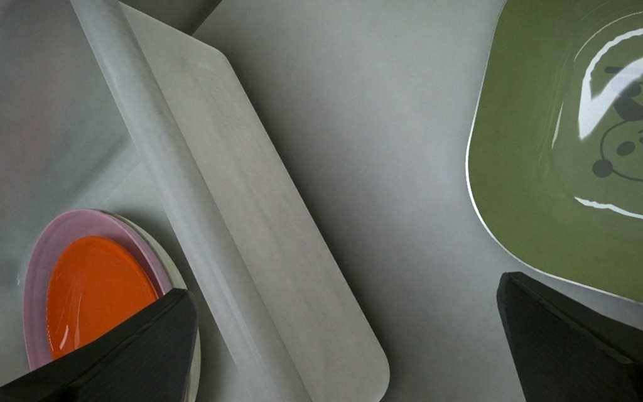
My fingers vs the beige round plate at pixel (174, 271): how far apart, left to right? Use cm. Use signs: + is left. 10.5
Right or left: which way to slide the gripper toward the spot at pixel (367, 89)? right
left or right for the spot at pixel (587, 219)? right
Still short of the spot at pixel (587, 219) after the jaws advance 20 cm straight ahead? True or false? False
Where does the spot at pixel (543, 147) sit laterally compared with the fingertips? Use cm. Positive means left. -9.9
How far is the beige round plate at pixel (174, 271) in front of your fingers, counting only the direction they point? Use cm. 14.3
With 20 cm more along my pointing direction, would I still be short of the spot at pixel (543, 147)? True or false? False
